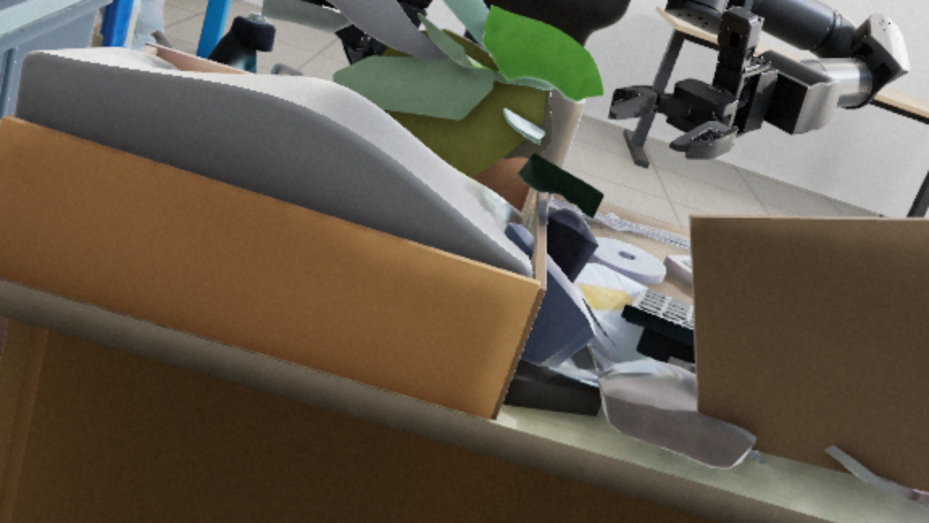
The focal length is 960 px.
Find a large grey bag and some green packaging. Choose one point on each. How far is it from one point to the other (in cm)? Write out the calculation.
Large grey bag: at (208, 112), depth ≈ 57.9 cm
Green packaging: at (528, 37), depth ≈ 76.0 cm
Difference in the image plane ≈ 20.5 cm
Depth difference = 76.0 - 57.9 = 18.1 cm
Total distance = √(difference in the image plane² + depth difference²) = √(20.5² + 18.1²) = 27.3 cm
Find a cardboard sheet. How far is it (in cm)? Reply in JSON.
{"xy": [795, 333], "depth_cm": 62.3}
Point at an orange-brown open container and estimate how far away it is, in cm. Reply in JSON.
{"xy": [466, 334], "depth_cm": 61.7}
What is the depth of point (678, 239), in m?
1.149
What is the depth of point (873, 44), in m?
1.456
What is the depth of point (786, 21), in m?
1.476
